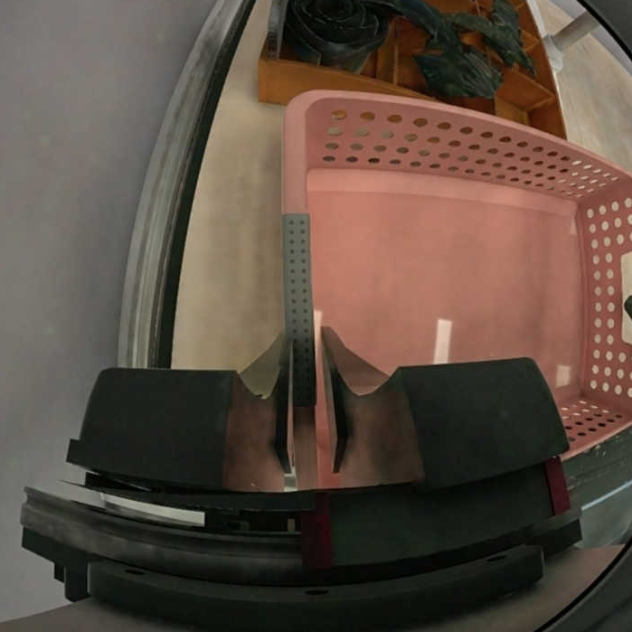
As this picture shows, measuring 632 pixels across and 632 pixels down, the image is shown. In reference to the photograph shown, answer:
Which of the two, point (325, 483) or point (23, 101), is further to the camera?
point (325, 483)

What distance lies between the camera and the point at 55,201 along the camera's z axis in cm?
12.2

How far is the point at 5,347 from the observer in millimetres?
99

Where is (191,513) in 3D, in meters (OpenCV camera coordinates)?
(-0.101, 0.161, 0.209)

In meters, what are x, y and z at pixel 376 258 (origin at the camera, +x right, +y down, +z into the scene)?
(0.041, -0.039, 0.211)

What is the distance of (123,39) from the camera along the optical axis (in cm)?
12.0

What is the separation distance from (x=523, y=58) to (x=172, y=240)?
0.36 meters

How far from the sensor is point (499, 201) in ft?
0.72

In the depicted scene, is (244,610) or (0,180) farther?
(0,180)

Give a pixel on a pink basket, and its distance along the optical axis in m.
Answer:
(477, 251), 0.218 m

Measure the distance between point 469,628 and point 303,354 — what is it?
113 mm

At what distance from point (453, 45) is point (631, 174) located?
177 millimetres

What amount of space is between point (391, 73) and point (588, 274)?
9.85 inches

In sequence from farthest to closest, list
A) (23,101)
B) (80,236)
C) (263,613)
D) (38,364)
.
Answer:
(80,236)
(38,364)
(23,101)
(263,613)

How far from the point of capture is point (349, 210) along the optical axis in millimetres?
207

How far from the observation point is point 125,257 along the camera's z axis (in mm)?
230

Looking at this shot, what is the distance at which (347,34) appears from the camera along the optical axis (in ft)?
0.45

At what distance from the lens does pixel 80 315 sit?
0.17 metres
